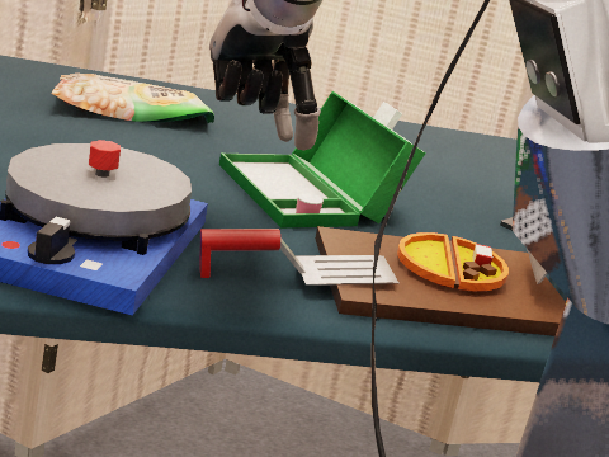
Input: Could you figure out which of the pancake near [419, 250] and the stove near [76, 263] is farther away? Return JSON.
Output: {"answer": "pancake"}
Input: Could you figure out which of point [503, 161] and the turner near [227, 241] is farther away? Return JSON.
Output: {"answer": "point [503, 161]"}
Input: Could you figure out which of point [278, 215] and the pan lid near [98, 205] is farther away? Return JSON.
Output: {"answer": "point [278, 215]"}
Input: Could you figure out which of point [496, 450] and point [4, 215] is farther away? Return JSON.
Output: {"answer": "point [496, 450]"}
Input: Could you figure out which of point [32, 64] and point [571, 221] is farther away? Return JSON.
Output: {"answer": "point [32, 64]"}
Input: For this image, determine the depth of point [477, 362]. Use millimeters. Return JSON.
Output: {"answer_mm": 803}
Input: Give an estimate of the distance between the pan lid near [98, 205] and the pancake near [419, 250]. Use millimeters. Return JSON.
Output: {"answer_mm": 319}
